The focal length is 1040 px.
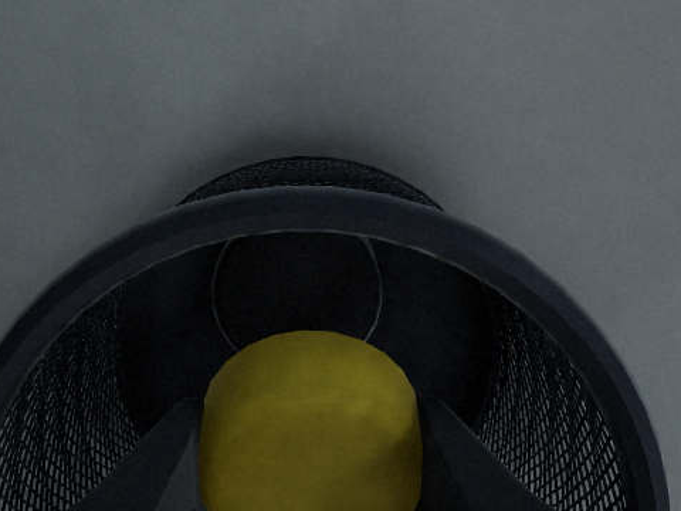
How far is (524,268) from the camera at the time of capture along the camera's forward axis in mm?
122

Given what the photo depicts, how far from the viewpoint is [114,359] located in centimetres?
21.4

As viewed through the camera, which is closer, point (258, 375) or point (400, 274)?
point (258, 375)

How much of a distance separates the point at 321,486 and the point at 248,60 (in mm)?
112

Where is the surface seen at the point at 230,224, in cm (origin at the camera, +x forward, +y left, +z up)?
(12.0, 1.3, 0.4)

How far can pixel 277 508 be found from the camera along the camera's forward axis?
0.129 meters

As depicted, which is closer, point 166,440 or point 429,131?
point 166,440

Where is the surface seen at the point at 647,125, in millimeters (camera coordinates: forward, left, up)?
(219, -64, 27)

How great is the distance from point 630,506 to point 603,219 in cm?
10.2

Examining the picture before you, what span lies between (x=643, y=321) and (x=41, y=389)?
13.2 cm

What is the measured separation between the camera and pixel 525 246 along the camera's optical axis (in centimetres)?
22.4

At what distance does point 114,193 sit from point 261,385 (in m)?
0.107

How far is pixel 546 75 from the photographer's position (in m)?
0.217

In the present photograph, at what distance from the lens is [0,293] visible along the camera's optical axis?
0.222 meters

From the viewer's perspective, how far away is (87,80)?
0.703 ft

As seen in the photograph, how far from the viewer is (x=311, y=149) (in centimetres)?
21.8

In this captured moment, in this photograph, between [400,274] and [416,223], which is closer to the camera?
[416,223]

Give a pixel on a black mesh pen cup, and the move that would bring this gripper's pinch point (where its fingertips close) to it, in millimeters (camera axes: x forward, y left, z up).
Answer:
(454, 317), offset (84, -28, 11)
